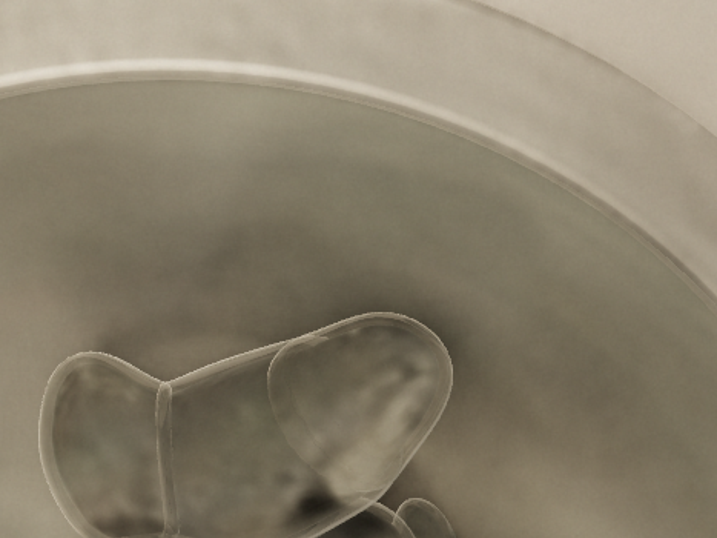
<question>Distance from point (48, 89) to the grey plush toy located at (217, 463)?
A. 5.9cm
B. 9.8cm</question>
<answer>A</answer>
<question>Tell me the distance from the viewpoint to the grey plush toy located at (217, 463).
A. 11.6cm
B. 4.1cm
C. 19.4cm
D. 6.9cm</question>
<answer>A</answer>
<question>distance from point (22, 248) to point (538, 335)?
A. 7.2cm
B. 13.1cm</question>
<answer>A</answer>
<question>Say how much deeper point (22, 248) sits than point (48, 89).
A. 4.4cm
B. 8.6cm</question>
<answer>A</answer>
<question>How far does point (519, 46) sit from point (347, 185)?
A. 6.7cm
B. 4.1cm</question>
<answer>B</answer>
